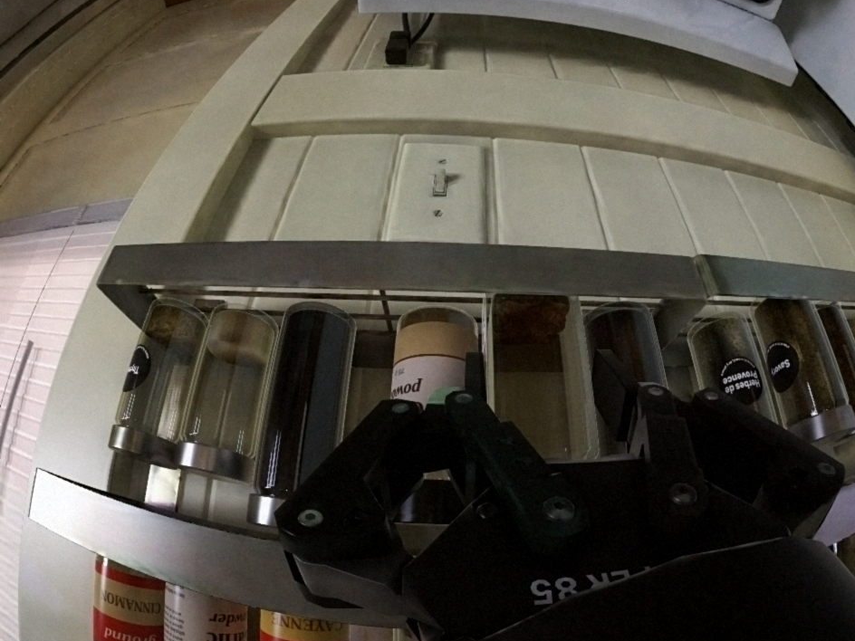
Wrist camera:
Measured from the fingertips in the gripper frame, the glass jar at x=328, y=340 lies 9.6 cm left, 0.3 cm up and 2.6 cm forward.
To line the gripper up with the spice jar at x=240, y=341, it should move 14.6 cm left and 0.1 cm up.
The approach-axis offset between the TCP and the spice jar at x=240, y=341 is 2.6 cm.
